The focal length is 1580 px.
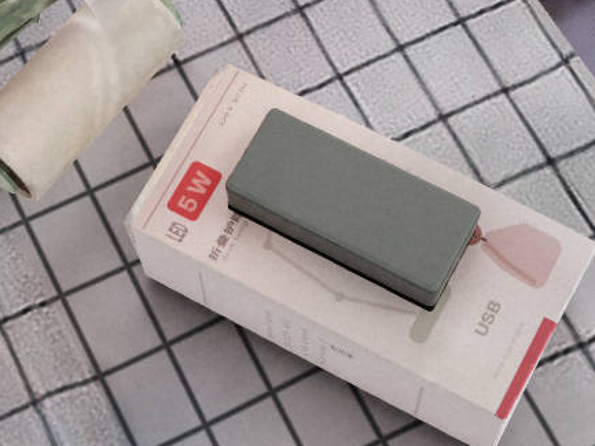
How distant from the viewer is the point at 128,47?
67.5 centimetres

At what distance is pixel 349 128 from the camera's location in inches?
30.85

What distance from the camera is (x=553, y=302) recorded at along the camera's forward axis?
75.2 cm

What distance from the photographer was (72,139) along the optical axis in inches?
26.37

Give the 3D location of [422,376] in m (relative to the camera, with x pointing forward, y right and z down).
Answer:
(0.741, 0.057, 0.070)

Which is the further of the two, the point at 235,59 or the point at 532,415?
the point at 235,59

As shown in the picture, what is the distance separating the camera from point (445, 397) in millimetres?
749

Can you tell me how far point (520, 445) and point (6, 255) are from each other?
28.4 centimetres

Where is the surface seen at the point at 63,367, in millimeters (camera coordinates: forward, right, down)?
(824, -122, 75)

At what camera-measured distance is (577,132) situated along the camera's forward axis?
86.6 cm

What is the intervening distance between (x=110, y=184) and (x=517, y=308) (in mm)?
238

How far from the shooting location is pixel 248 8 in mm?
894

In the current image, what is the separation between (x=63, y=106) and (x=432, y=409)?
24.4 centimetres

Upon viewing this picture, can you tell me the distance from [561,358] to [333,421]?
120 mm

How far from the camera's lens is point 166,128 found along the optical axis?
0.87m
